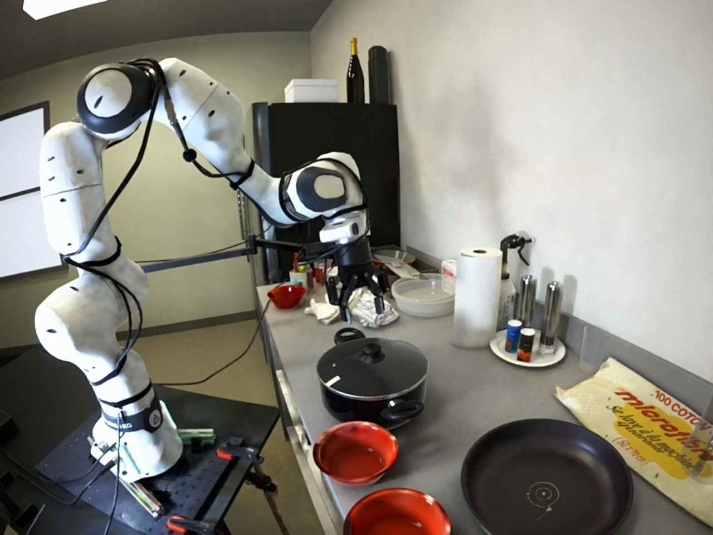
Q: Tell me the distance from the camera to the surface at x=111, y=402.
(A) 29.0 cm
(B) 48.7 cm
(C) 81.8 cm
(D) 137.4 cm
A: B
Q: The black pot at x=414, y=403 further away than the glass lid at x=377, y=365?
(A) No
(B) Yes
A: A
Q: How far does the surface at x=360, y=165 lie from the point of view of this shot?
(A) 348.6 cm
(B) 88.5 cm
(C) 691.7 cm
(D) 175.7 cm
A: D
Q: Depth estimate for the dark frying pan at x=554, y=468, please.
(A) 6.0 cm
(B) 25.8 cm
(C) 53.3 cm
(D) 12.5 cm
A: C
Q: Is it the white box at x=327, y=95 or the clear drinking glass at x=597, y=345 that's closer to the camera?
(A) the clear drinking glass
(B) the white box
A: A
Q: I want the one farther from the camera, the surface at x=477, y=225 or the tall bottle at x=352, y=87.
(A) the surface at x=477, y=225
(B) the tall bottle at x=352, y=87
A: B
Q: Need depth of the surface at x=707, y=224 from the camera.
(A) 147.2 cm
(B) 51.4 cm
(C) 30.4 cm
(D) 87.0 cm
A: B
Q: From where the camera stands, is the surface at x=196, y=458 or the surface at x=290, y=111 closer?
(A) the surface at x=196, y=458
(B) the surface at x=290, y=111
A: A
